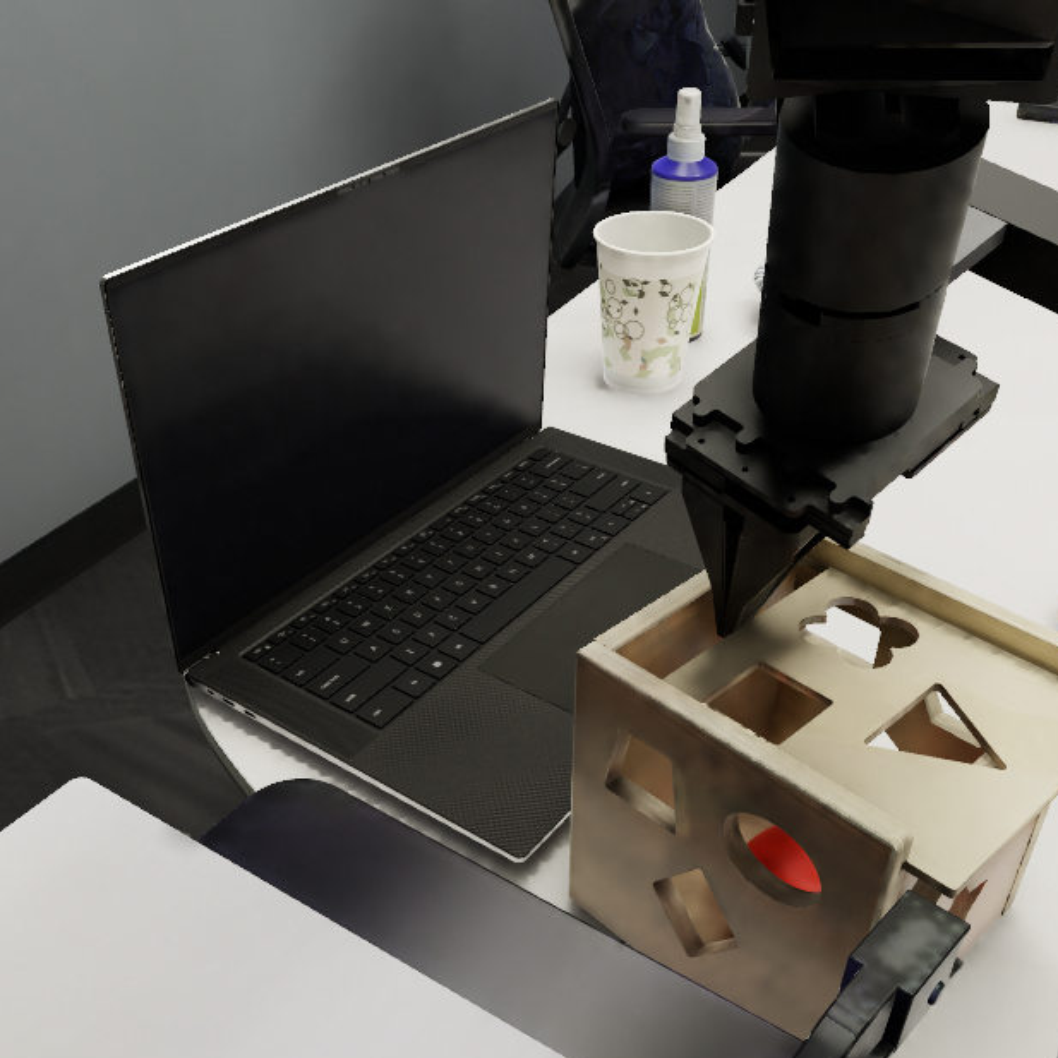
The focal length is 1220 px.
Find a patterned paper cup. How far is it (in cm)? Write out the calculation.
Pixel: (657, 273)
Endpoints: (654, 211), (654, 393)
Size in pixels = 393 - 211 = 182 px
Actual size ≈ 13.7 cm
Distance = focal length × actual size / size in pixels = 1220 × 13.7 / 182 = 91.8 cm
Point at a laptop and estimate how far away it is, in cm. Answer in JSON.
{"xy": [287, 558], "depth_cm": 69.9}
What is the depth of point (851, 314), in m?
0.37
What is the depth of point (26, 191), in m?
1.70
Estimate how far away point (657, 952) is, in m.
0.51
